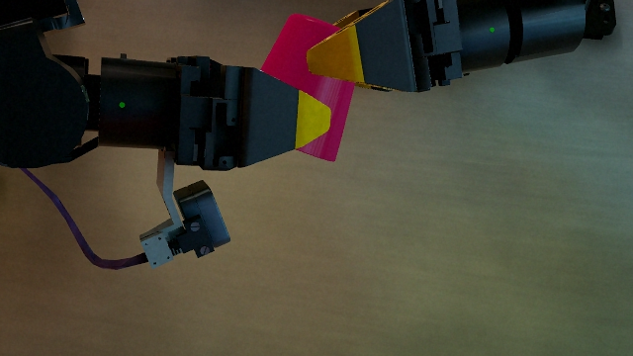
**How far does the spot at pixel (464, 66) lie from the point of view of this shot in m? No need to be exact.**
0.49 m

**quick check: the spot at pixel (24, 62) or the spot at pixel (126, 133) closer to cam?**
The spot at pixel (24, 62)

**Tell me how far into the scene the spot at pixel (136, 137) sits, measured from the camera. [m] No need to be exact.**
0.44 m

